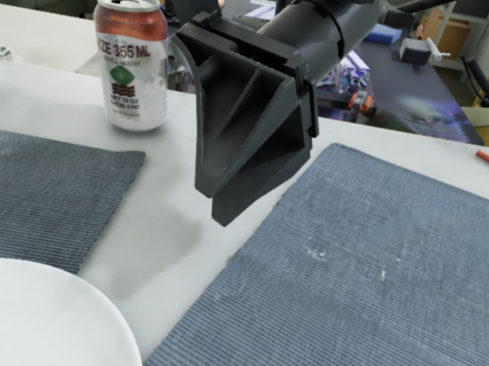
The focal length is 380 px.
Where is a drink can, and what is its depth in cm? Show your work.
Pixel: (120, 20)
Edge pixels: (99, 64), (167, 64)
Size in pixels = 167 - 99 = 68 px
True size ~ 6.4 cm
Distance = focal length * true size / size in pixels = 380 * 6.4 / 68 = 35.8 cm
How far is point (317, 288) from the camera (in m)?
0.28
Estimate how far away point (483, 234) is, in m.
0.35
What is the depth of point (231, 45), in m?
0.23
